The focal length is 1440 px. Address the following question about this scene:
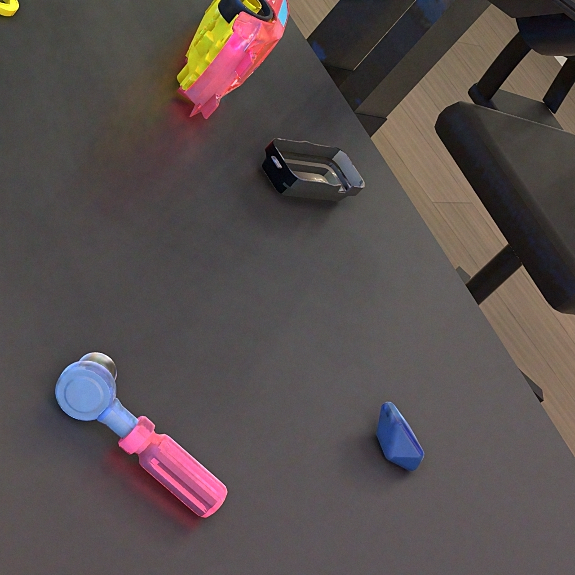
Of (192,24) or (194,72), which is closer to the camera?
(194,72)

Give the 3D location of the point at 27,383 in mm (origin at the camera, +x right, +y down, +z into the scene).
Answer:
(-169, 62, 936)

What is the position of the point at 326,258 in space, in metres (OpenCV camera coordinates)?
(0.035, -0.026, 1.300)

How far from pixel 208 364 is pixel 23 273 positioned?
0.517 ft

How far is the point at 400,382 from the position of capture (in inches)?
48.77

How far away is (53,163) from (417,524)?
397 millimetres

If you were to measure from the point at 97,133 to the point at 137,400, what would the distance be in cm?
29.0

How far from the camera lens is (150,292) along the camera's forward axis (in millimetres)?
1091

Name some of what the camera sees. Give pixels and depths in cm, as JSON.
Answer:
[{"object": "black tray", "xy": [332, 180], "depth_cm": 139.5}]

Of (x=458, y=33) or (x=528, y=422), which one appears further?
(x=458, y=33)

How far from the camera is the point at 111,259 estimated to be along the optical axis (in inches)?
42.80

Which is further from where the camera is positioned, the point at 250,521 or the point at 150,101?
the point at 150,101

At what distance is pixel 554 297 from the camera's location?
248.0 cm

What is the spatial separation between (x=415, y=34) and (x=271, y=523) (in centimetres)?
106.6

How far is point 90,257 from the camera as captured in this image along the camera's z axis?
107.2 cm

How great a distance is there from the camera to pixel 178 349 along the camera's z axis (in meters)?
1.066

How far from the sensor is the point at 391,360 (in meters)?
1.253

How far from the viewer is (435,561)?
3.594 ft
